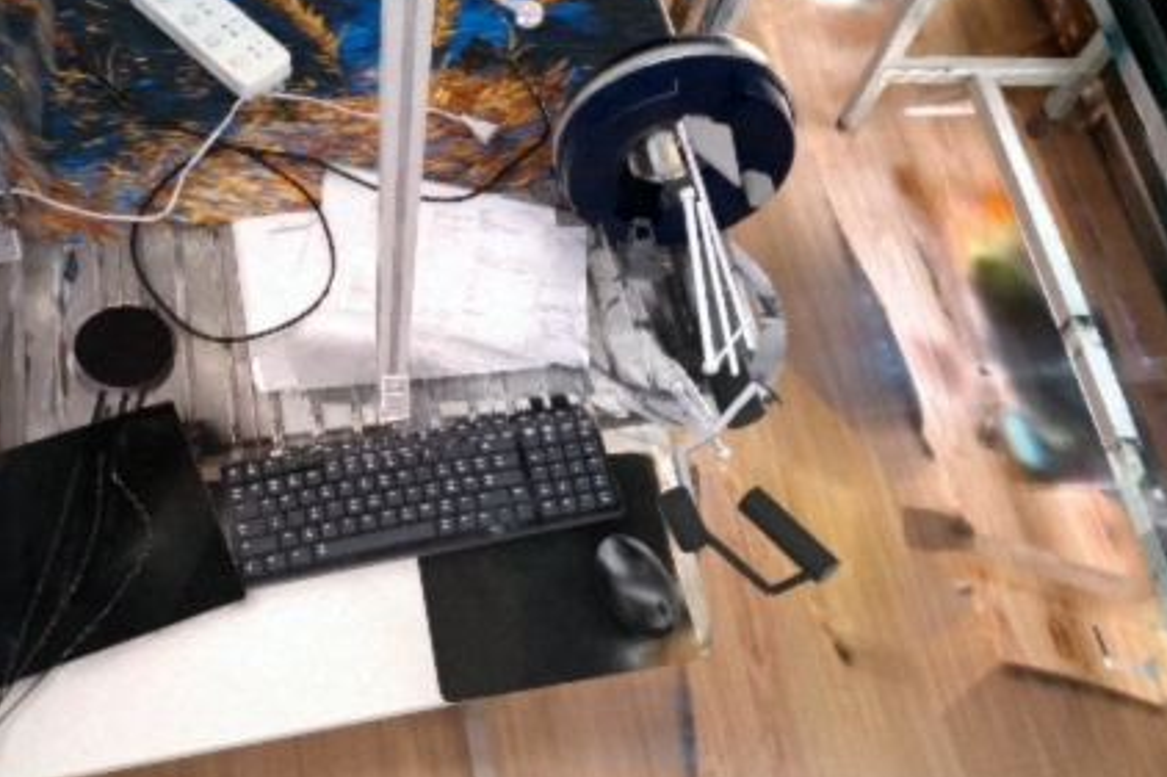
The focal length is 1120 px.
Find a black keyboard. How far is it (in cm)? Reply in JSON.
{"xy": [377, 510], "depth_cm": 110.2}
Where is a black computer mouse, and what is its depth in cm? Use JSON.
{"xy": [642, 579], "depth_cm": 108.9}
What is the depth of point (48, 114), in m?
1.24
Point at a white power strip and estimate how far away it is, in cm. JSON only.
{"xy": [194, 1], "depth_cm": 129.5}
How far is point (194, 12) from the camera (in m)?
1.29
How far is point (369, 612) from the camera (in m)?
1.08
